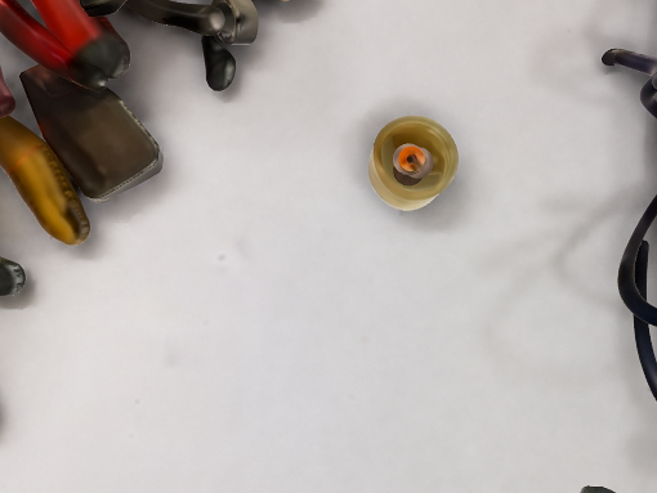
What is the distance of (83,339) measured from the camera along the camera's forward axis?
0.908 ft

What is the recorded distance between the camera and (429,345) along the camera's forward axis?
0.284 meters

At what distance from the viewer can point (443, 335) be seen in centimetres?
28.4

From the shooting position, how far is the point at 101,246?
28.1cm

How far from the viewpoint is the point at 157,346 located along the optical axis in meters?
0.278

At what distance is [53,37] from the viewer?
262mm

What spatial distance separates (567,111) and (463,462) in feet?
0.451

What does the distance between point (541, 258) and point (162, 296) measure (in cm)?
14.1

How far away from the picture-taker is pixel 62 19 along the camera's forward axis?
0.260 m

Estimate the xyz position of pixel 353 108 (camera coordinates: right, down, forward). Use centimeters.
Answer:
(0.9, -5.2, 29.2)

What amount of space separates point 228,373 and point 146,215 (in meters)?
0.065

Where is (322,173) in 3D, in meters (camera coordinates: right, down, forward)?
(-0.002, -0.027, 0.288)

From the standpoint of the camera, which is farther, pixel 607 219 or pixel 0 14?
pixel 607 219

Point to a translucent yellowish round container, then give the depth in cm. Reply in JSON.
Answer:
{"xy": [442, 146], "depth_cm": 27.8}

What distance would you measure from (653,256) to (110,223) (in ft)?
0.664

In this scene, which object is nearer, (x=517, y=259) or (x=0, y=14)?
(x=0, y=14)

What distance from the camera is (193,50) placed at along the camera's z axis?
29.0 centimetres
